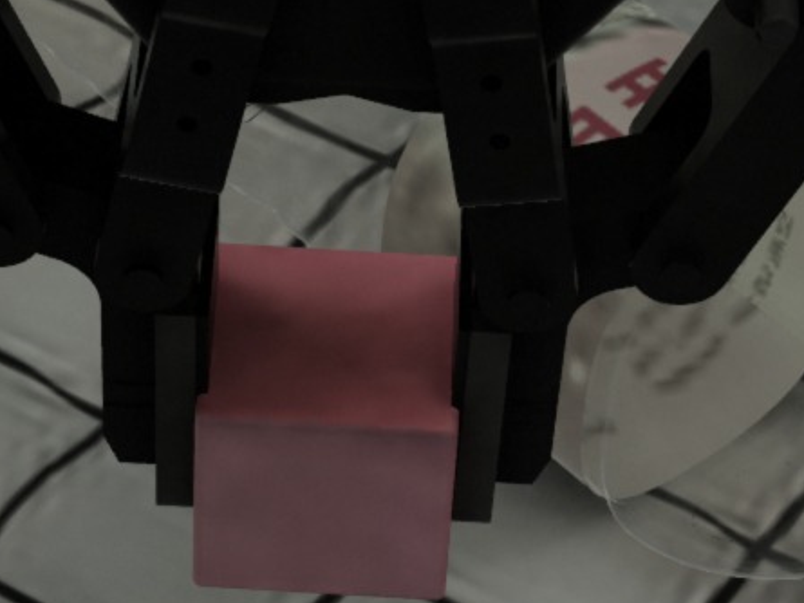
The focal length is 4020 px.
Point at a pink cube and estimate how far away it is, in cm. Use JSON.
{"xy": [362, 383], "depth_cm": 50.4}
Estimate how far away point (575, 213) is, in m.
0.49
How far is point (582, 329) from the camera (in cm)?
58.1
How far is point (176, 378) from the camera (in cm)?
50.0
